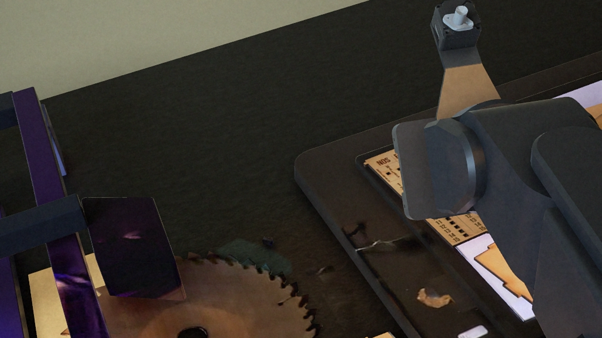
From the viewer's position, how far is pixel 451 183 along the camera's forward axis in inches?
17.37

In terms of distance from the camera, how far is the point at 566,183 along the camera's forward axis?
0.335 m

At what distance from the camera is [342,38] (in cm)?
95.1

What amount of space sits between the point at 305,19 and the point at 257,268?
0.488m

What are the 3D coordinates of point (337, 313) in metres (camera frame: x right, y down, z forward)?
(0.028, 0.110, 0.584)

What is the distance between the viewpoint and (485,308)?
534 mm

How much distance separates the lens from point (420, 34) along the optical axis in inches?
36.81

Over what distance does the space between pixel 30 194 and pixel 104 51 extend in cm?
25.4

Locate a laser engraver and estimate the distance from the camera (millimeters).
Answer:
[146,253], 519 millimeters

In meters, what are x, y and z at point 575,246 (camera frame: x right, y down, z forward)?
(0.112, 0.032, 0.314)

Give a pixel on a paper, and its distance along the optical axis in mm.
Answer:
[475,250], 577 mm

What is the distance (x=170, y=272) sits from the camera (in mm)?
513

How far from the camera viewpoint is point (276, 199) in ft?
2.318

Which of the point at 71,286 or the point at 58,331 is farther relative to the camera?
the point at 58,331

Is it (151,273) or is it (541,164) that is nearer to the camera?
(541,164)

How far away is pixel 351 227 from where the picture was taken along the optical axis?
0.633 meters

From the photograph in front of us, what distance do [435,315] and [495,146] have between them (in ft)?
0.646

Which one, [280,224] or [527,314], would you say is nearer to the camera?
[527,314]

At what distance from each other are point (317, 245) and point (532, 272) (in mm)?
292
